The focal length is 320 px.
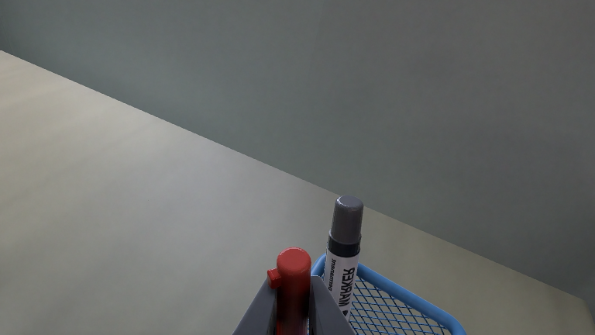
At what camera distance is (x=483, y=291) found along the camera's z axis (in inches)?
11.55

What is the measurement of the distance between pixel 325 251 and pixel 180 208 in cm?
14.0

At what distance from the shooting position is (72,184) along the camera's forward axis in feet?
0.99

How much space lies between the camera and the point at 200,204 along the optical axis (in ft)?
1.02

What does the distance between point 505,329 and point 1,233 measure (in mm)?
410

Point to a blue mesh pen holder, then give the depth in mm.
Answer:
[402,297], 159 mm

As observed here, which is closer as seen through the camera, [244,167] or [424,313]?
[424,313]

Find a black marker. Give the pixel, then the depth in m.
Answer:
(339, 261), 0.149 m

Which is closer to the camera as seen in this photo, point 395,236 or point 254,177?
point 395,236

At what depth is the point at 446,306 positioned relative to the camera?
10.80 inches

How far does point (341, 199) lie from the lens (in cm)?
14.5

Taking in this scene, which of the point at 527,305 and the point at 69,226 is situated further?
the point at 527,305

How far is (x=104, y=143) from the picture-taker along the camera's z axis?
35.6 centimetres

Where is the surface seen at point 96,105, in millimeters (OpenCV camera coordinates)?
(-254, -79, 409)

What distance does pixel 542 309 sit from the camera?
0.955 ft

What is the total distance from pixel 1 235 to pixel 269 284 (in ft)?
0.89

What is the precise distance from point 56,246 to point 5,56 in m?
0.38

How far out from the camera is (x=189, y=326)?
224mm

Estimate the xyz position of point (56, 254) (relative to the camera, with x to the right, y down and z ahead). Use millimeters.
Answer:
(-183, 66, 246)
